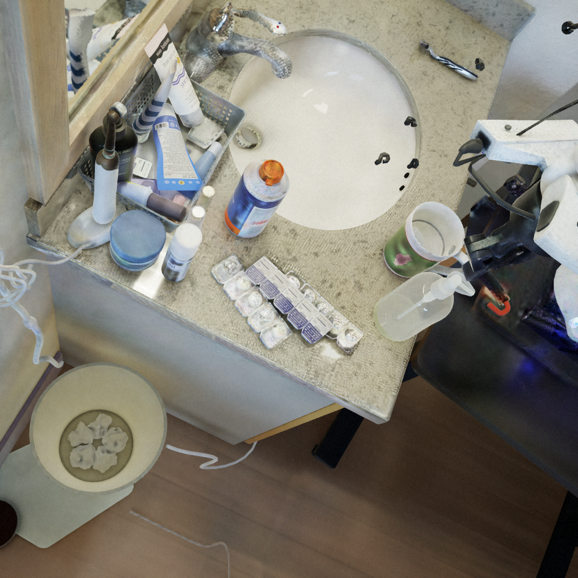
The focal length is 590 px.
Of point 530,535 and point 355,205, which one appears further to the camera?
point 530,535

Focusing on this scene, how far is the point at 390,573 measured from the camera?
168.6 cm

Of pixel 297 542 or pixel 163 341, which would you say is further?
pixel 297 542

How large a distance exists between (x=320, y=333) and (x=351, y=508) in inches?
40.70

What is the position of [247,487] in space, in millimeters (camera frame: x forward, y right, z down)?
(1641, -116, 554)

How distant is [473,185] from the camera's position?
5.733ft

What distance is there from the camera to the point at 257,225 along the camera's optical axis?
2.802 ft

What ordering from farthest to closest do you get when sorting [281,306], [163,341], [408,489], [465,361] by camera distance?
1. [408,489]
2. [163,341]
3. [465,361]
4. [281,306]

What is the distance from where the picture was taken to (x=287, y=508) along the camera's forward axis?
1.66 meters

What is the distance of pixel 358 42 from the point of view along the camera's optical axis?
1114 mm

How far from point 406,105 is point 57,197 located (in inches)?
26.69

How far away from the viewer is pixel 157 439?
1.27 m

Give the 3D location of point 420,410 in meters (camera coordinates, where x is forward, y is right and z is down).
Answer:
(1.889, 0.421, 0.390)

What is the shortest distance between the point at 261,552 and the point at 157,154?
3.859 ft

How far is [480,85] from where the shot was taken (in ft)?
3.85

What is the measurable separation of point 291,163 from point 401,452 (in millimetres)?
1069

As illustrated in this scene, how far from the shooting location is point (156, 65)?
2.677 feet
